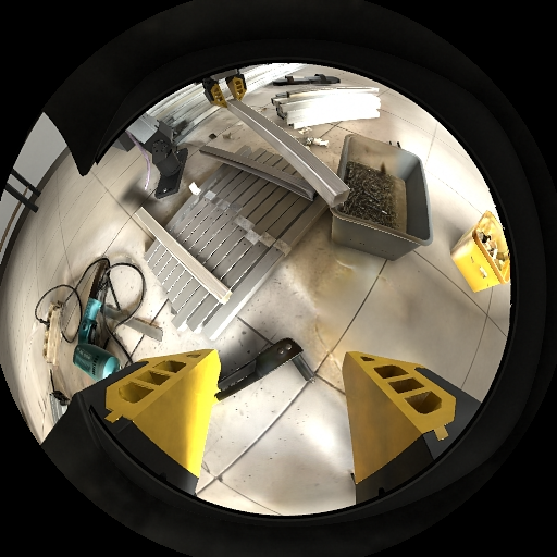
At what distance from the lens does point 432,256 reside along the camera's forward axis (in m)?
0.335

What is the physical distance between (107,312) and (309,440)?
51.8 centimetres

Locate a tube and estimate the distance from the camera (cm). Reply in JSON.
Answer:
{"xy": [322, 180], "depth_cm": 20.5}

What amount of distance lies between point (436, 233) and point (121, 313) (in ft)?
2.436

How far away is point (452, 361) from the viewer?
0.266 metres

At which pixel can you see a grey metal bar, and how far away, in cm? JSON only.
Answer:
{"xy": [269, 263], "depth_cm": 33.6}

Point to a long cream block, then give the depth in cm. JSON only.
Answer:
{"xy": [58, 307], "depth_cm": 35.1}

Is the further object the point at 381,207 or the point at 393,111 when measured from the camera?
the point at 393,111

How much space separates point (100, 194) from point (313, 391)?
3.152ft

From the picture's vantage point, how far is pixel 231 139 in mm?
501

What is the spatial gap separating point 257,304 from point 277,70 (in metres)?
1.170

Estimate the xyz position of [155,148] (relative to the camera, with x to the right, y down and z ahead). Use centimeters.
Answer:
(-29.6, -31.1, 34.6)

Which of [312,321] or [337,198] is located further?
[312,321]

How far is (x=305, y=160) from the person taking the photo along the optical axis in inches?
8.50

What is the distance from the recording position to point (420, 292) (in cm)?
31.7

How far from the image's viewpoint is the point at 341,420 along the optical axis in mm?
266

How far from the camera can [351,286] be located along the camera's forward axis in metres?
0.334

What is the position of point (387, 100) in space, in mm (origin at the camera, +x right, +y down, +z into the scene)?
(503, -818, 563)

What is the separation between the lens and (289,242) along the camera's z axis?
345mm

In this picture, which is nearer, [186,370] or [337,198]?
[186,370]
